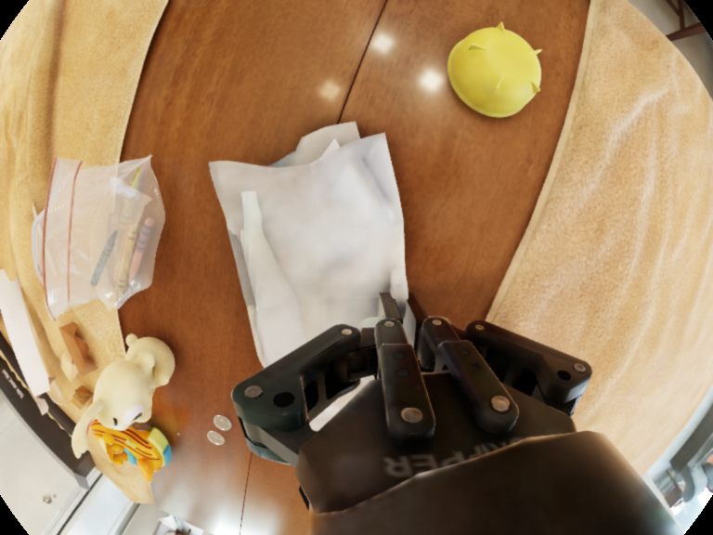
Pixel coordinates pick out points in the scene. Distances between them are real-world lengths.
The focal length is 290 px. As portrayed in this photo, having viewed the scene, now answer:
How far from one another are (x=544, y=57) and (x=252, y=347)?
31.3cm

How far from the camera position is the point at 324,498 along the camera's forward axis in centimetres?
4.8

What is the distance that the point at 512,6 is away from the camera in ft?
0.418

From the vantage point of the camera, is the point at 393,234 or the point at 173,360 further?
the point at 173,360

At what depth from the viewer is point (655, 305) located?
0.576 ft

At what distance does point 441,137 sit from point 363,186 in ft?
0.218

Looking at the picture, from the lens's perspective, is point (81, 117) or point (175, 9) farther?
point (81, 117)

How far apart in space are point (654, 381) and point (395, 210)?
1.303ft

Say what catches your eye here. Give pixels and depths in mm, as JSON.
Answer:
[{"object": "clear plastic bag", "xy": [76, 254], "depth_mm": 128}, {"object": "cream bunny toy", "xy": [117, 384], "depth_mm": 143}, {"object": "white long box", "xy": [48, 375], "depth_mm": 217}, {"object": "yellow bowl", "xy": [479, 77], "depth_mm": 127}]

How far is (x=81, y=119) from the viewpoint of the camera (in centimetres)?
15.8

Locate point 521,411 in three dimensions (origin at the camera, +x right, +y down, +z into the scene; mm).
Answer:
(49, 43, 70)

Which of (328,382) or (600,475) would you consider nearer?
(600,475)

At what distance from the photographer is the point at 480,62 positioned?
121 mm

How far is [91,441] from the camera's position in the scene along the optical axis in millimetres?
312

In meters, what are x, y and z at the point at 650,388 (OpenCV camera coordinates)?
(0.372, 0.153, 0.210)

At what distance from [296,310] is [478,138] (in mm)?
156

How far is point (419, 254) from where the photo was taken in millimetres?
186

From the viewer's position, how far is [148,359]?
0.175 meters
